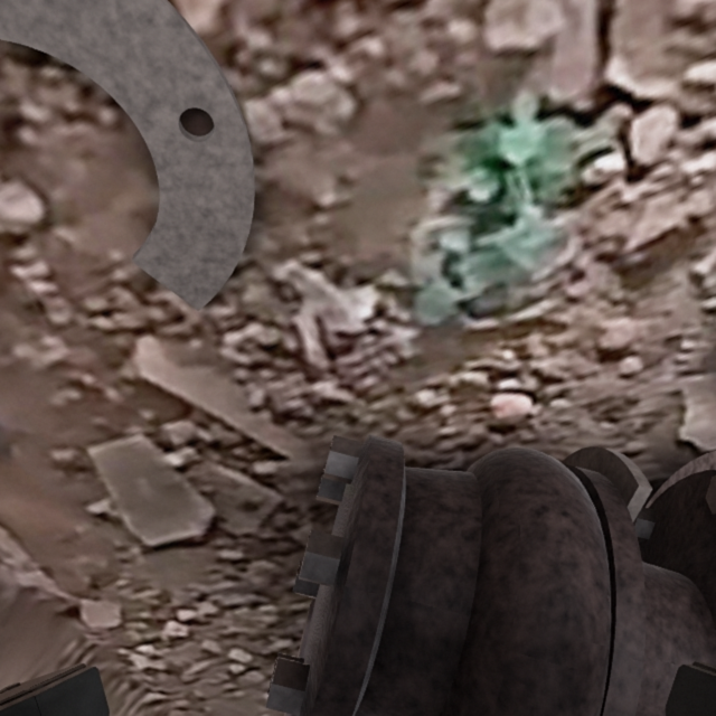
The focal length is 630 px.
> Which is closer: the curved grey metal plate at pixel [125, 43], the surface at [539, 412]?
curved grey metal plate at pixel [125, 43]
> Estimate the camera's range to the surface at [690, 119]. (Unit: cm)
13.7
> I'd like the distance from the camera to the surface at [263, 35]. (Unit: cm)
12.1
